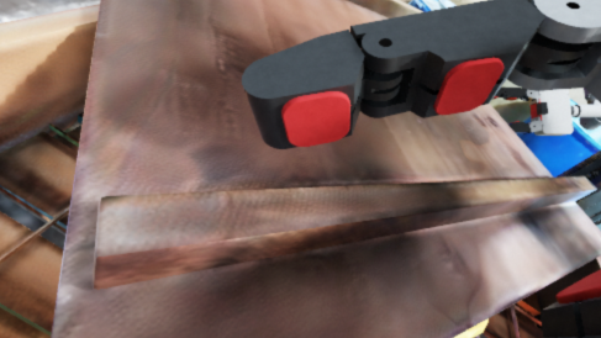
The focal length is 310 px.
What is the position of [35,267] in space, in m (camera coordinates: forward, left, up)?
(0.197, 0.150, -0.054)

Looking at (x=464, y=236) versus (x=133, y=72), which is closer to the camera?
(x=133, y=72)

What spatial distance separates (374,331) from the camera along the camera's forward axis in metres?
0.156

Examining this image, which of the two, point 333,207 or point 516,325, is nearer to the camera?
point 333,207

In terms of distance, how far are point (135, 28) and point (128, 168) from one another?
0.113m

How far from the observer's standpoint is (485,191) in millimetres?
223

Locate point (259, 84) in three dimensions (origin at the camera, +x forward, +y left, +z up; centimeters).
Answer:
(12.5, 1.6, 3.6)

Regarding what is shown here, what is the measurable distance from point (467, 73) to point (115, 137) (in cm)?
16.7

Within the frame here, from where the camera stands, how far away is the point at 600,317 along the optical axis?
0.270 ft

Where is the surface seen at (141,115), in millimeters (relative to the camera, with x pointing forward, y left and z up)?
(169, 84, 30)

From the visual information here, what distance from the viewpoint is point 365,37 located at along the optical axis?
13.0 centimetres

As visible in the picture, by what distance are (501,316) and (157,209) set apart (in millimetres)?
381

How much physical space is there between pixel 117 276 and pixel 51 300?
115mm

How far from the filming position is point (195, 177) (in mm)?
162

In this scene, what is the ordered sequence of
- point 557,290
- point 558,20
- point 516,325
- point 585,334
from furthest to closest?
point 557,290
point 516,325
point 558,20
point 585,334

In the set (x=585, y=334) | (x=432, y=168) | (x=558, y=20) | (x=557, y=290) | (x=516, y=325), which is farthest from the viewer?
(x=557, y=290)

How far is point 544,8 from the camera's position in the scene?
128 mm

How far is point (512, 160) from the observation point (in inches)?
14.34

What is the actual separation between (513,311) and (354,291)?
0.948ft

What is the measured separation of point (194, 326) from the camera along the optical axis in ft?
0.415

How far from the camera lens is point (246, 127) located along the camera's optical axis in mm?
197

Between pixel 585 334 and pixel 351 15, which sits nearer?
pixel 585 334

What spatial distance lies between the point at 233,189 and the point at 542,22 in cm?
17.3
